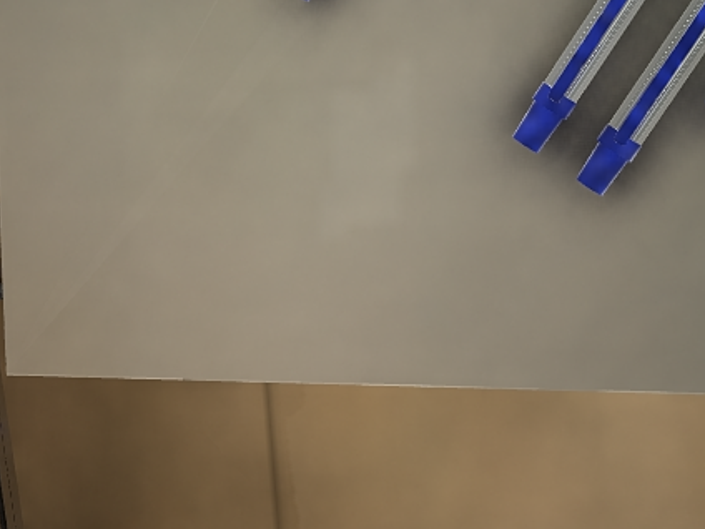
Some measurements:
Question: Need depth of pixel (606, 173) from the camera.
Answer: 26.0 cm

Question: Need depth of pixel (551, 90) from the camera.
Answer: 25.8 cm

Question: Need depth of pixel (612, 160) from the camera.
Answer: 25.9 cm

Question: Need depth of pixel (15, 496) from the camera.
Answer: 90.4 cm

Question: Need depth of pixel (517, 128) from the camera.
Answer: 26.5 cm

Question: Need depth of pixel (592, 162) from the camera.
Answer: 26.1 cm

